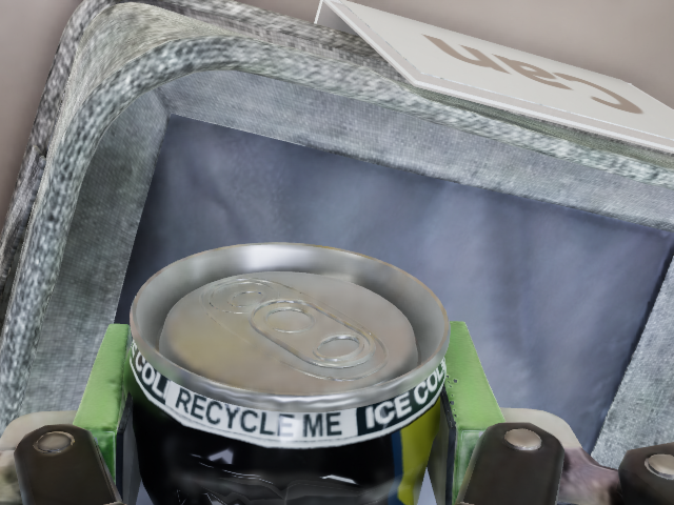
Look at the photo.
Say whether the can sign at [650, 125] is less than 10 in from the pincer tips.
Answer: yes
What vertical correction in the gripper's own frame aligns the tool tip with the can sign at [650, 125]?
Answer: up 0.9 in
